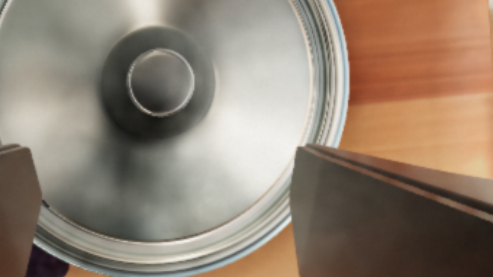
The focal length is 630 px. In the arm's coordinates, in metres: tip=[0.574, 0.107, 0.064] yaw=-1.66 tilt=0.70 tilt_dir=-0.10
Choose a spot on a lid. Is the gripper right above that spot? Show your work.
Lid: pixel (183, 45)
Where the gripper would land: (176, 134)
Error right in the image: about 0.002 m
Error up in the image: about 0.020 m
Image right, in the arm's axes = (cos(yaw), sin(yaw)) = (cos(-1.66), sin(-1.66)) = (-0.089, -0.996)
Image up, in the arm's axes = (-sin(yaw), cos(yaw)) = (0.996, -0.089)
Move = error right * image right + error up * image up = 0.002 * (-0.089, -0.996) + 0.020 * (0.996, -0.089) = (0.020, -0.004) m
Target = tip + move = (0.574, 0.107) + (0.020, -0.004) = (0.594, 0.103) m
Distance to move = sqrt(0.020^2 + (-0.004)^2) = 0.02040 m
Lined up (within 0.02 m)? 0.02040 >= 0.02, so no
